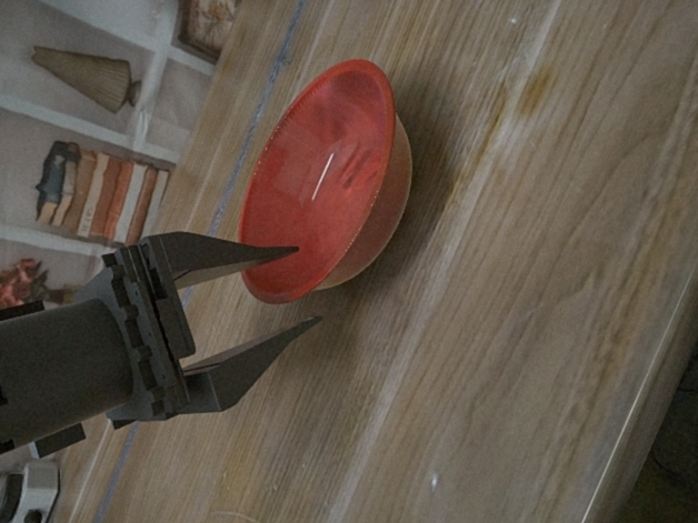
1. I want to know how far the spot at x=459, y=70 is from the red bowl at x=320, y=174.
129 mm.
2. Is the red bowl at x=320, y=174 out past 200 mm from the camera? Write 1 for yes and 0 for no.
1
3. Is the spot at x=437, y=279 nearer to the camera than the spot at x=213, y=220, or the other way round?
The spot at x=437, y=279.
4. quick check: the spot at x=288, y=479 or the spot at x=637, y=78 closer to cam?
The spot at x=637, y=78.
5. the depth at the spot at x=579, y=213?
206 mm.
6. distance the spot at x=318, y=498 and the spot at x=637, y=78
273 mm.
7. From where this photo was taken, how far away is the spot at x=459, y=70?
295 mm.
